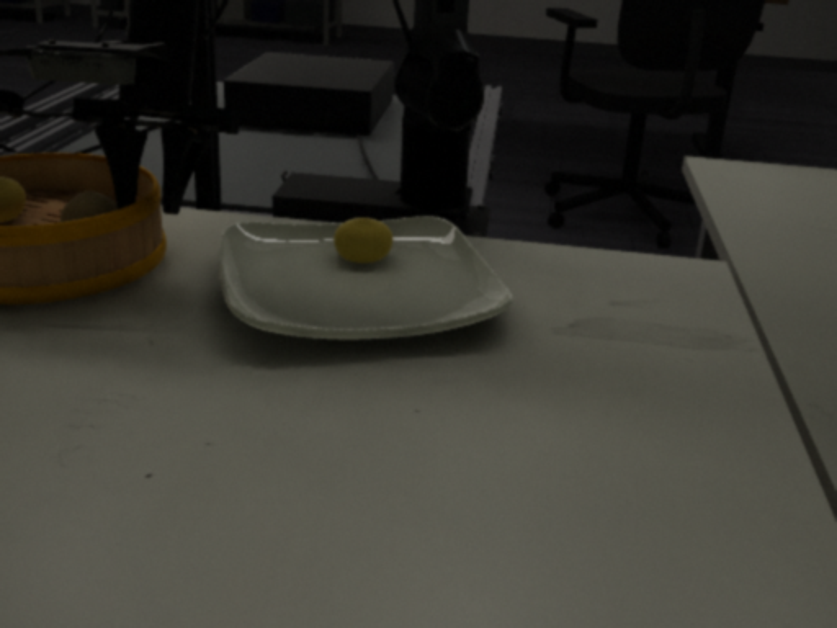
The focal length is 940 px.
**need width of the yellow steamed bun @ (365, 249)
Give it in cm. Roughly is fine. Return JSON.**
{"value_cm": 5}

**depth of the yellow steamed bun @ (365, 249)
Give it in cm. Roughly is fine. Return JSON.**
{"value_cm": 85}

**Distance of the white square plate @ (332, 305) from the lens, in cm? Roughly is fine. Return JSON.**
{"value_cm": 78}

